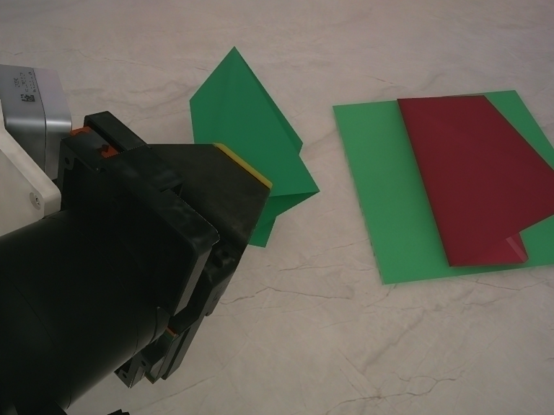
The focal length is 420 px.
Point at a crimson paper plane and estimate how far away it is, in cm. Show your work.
Pixel: (477, 202)
Opposite edges: (463, 95), (515, 263)
Size in pixels = √((515 - 463)² + (263 - 95)²) = 176 px
Physical size ≈ 13.3 cm
Distance = focal length × physical size / size in pixels = 420 × 13.3 / 176 = 31.7 cm
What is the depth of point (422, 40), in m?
0.477
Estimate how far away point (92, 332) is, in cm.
11.9
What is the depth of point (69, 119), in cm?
16.5
